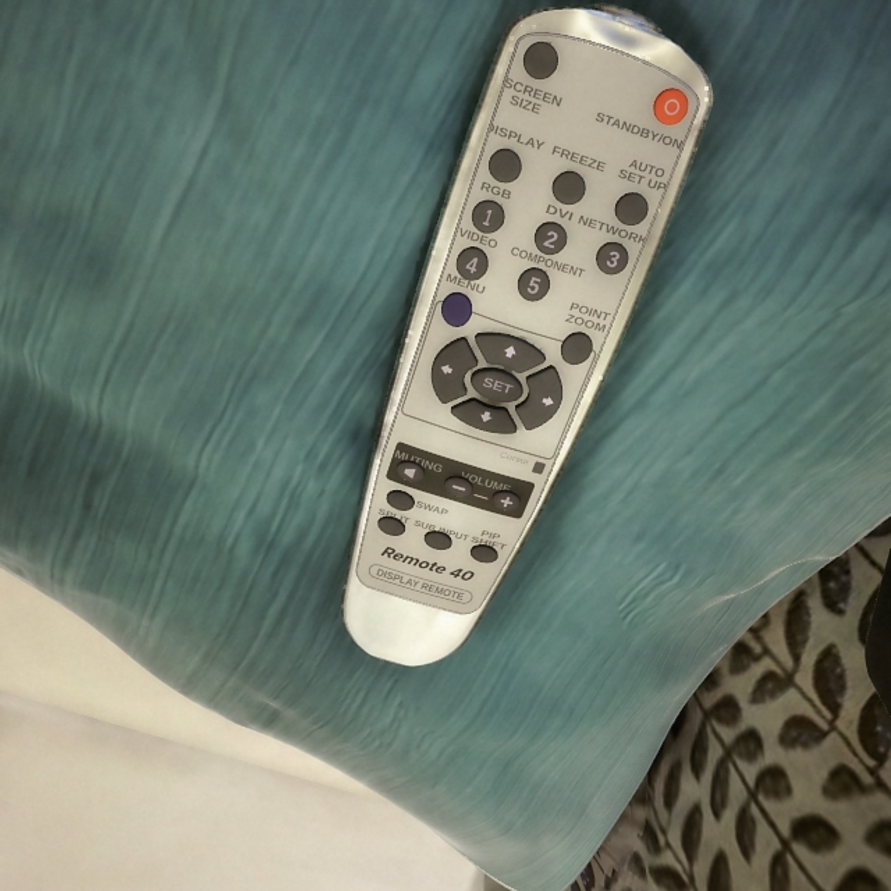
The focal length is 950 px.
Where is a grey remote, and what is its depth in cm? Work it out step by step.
Position in the image: (492, 407)
Endpoints: (395, 663), (628, 9)
Apparent span = sqrt((628 - 395)^2 + (663 - 9)^2) = 694 px
True span ≈ 16.5 cm
Distance = focal length * true span / apparent span = 950 * 16.5 / 694 = 22.6 cm
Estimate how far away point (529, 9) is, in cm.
20.1
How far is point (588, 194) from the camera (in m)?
0.199
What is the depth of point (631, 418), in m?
0.229
